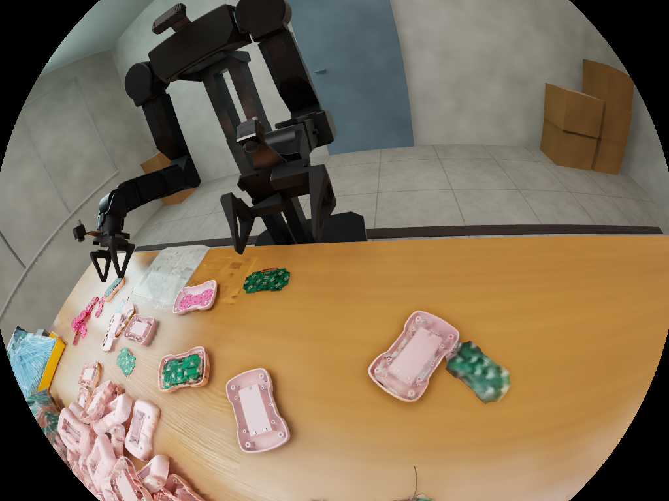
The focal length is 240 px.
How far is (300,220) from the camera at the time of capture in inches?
35.88

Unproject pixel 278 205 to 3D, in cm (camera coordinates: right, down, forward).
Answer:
(-7.8, -6.3, 32.2)

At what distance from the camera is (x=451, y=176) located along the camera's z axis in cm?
178.2

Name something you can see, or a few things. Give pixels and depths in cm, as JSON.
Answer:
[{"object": "pale pink top cover", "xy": [187, 302], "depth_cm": 32.9}, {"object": "grey sheet", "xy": [159, 277], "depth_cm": 39.5}, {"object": "pale pink bottom housing", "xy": [258, 424], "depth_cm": 17.4}, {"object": "green circuit board", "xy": [279, 279], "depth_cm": 32.2}]

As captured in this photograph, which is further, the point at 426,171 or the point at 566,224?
the point at 426,171

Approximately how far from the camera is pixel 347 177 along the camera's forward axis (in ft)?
6.976

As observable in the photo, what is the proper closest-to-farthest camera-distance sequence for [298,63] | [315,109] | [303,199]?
1. [298,63]
2. [315,109]
3. [303,199]

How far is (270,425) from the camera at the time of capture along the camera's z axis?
0.564 feet

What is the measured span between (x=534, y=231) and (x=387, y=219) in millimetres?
1026

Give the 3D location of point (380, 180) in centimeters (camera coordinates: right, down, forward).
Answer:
(39.8, -60.7, 196.1)

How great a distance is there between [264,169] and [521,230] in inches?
61.01

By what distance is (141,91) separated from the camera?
0.400 m

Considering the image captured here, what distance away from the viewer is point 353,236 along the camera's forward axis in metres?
1.119

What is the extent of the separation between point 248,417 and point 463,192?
187.6 centimetres

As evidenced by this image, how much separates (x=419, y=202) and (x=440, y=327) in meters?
1.548

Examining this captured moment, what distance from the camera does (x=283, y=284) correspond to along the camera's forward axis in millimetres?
313

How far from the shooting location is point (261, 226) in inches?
73.90

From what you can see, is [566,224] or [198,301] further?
[566,224]
